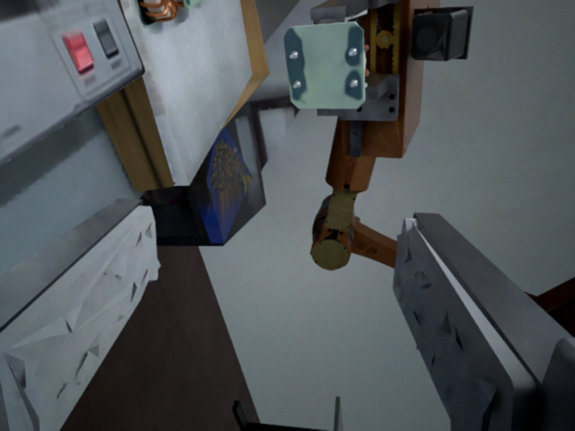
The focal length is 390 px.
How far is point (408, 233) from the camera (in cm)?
6.6
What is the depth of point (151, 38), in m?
0.282
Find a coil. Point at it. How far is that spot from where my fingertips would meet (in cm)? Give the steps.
Where the fingertips would meet: at (276, 248), depth ≈ 7.2 cm
Coil: at (332, 57), depth ≈ 17.1 cm
Forward = object depth - fingertip depth = 17.1 - 7.2 = 9.9 cm
Right of the fingertips ≈ 2.2 cm
Down from the fingertips ≈ -7.5 cm
Distance = √(forward² + right² + down²) = √(9.9² + 2.2² + (-7.5)²) = 12.6 cm
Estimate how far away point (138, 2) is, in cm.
26.3
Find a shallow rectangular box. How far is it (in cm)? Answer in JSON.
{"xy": [140, 154], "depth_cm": 32.1}
